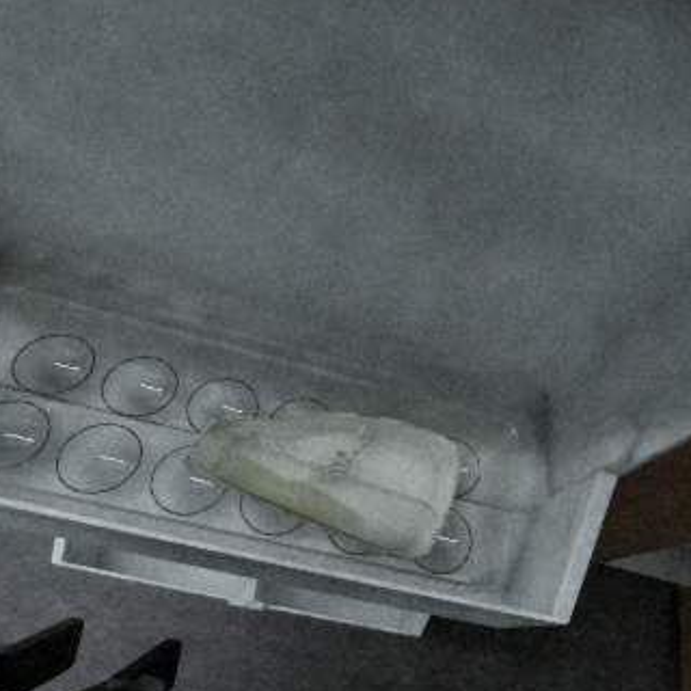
Q: Taking the surface at 398,96 as the reference, how far behind it is the translucent dish located at 368,497 in depth?
A: 79 millimetres.
Q: 100 millimetres: is the surface at 521,80 farther than that from the camera?
A: Yes.
Q: The surface at 597,651 — depth?
A: 1240 millimetres.
